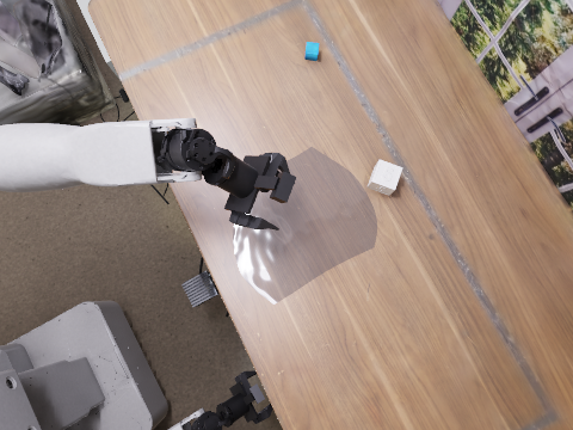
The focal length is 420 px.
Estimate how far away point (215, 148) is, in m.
0.613
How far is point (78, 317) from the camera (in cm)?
144.8
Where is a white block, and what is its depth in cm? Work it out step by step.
Location: (386, 176)
Endpoints: (379, 192), (390, 163)
Size in pixels = √((390 - 379)² + (192 - 163)²) = 31 px
Real size ≈ 6.6 cm
Depth = focal length × real size / size in pixels = 420 × 6.6 / 31 = 89.4 cm
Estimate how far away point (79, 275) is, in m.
1.718
